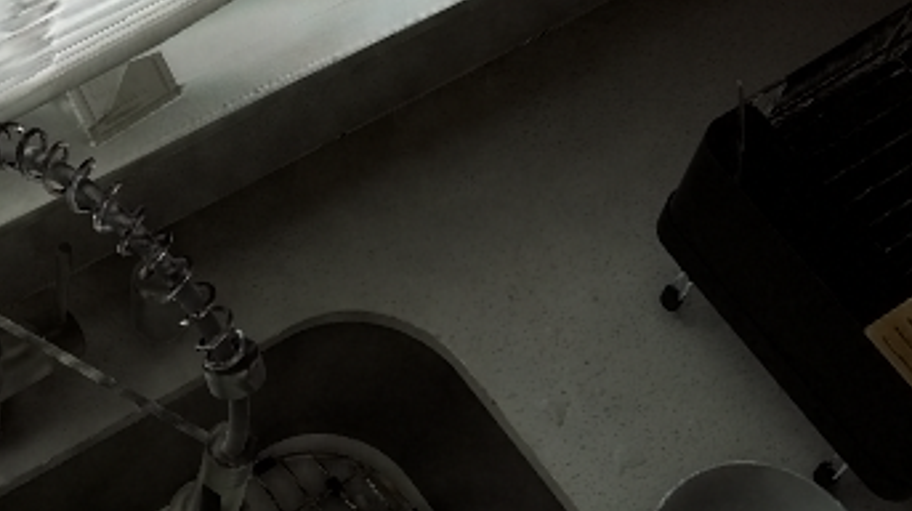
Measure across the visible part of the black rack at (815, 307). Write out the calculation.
Physical size ≈ 11.2 cm
Edges: (773, 343), (883, 250)
Size in the image = √((883 - 773)² + (343 - 250)²) = 144 px
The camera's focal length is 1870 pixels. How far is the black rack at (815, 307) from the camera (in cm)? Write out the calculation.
Distance = focal length × physical size / size in the image = 1870 × 11.2 / 144 = 145.4 cm
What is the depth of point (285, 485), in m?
1.663
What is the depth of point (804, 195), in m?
1.415
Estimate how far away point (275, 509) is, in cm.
165.3
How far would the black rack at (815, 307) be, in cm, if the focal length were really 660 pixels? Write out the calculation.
Distance = focal length × physical size / size in the image = 660 × 11.2 / 144 = 51.3 cm
